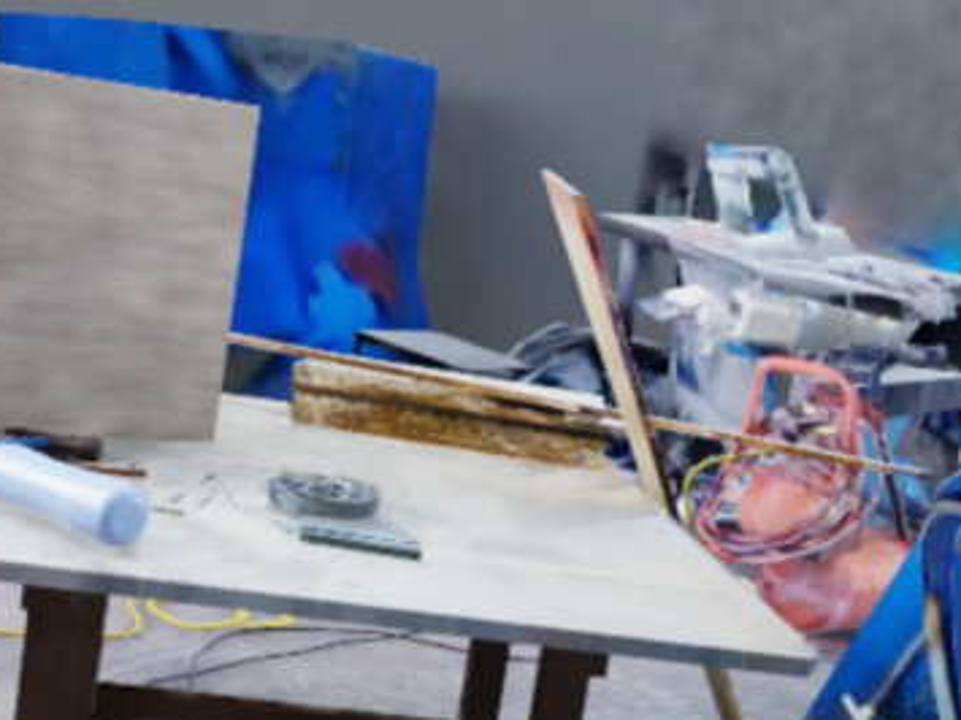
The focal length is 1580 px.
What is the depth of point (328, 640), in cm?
291.2
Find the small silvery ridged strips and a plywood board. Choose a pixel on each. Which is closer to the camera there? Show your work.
Small silvery ridged strips: at (331, 534), depth ~ 150.6 cm
Plywood board: at (656, 466), depth ~ 189.0 cm
Depths: 150.6 < 189.0
Answer: small silvery ridged strips
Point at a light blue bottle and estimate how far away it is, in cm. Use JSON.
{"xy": [12, 469], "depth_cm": 143.1}
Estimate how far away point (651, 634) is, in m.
1.373
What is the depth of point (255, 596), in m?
1.319
